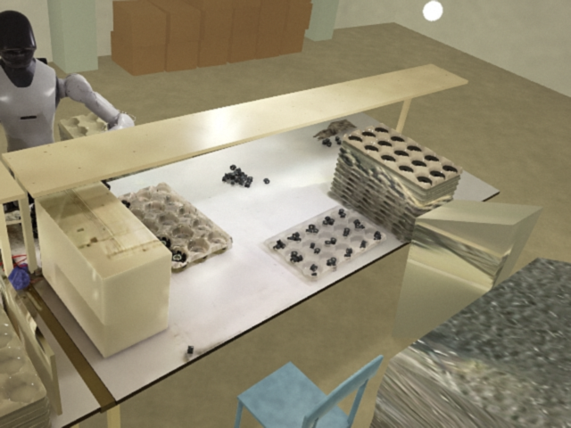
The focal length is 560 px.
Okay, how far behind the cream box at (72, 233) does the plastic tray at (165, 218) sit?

75 centimeters

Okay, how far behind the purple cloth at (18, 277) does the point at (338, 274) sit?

38 centimeters

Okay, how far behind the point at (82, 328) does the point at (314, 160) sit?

140 centimeters

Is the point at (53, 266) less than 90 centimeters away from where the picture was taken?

no

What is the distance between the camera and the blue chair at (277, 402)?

237 centimeters

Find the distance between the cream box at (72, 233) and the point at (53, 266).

28 centimeters

